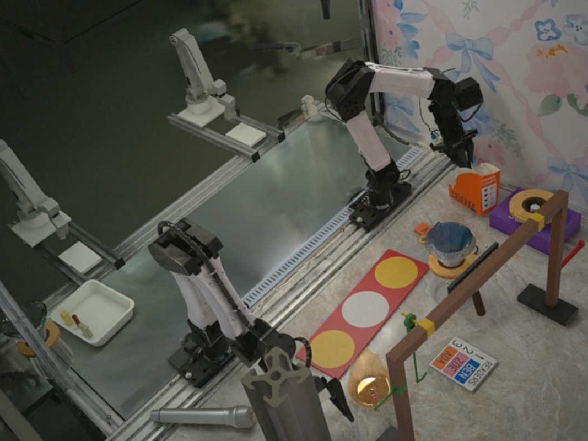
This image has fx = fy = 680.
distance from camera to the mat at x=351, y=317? Approx. 1.61 m.
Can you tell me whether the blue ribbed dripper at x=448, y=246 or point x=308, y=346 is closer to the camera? Point x=308, y=346.
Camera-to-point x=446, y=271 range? Approx. 1.51 m.
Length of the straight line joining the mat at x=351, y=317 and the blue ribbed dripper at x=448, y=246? Approx. 0.28 m.
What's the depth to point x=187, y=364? Approx. 1.58 m.
